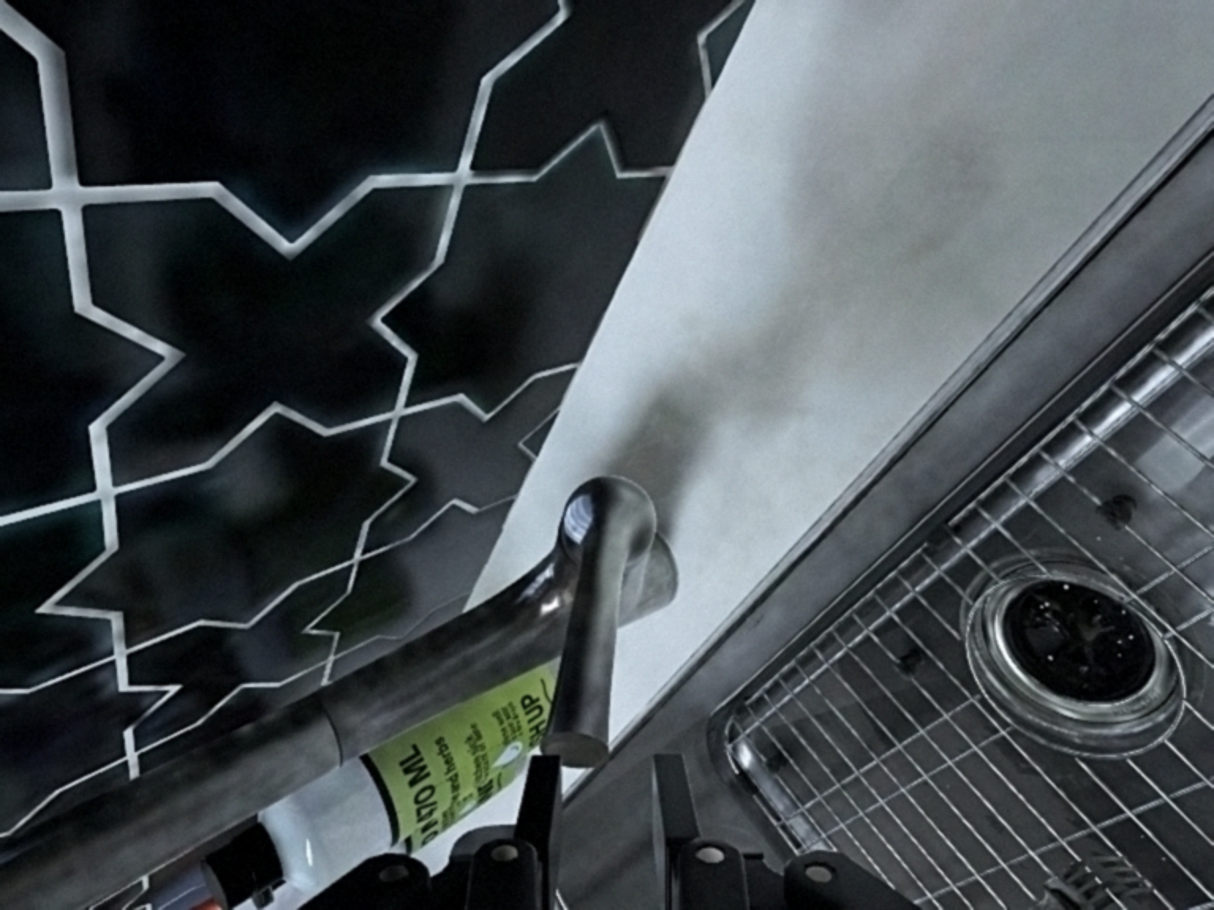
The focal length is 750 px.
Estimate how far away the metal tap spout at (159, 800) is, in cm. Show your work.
Physical size ≈ 2.8 cm
Opposite edges: (145, 772), (185, 853)
Size in pixels = √((185 - 145)² + (853 - 772)²) = 90 px
Depth = focal length × physical size / size in pixels = 750 × 2.8 / 90 = 23.3 cm
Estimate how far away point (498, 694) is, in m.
0.42
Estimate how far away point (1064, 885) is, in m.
0.50
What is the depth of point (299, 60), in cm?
17.9
